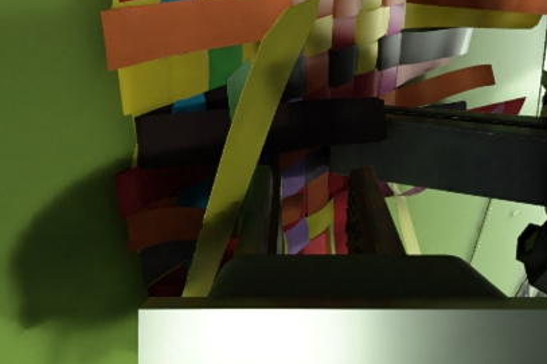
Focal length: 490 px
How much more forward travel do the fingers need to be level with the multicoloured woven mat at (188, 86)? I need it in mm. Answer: roughly 12 mm
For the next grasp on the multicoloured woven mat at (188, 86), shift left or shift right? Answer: left
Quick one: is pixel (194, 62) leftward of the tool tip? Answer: yes
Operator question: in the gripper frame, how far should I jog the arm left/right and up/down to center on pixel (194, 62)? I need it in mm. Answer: left by 33 mm / up by 38 mm
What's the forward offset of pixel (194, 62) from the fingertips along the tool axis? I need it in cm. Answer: roughly 1.4 cm
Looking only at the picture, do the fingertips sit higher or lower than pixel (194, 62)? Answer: lower
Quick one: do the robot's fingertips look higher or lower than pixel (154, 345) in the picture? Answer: higher
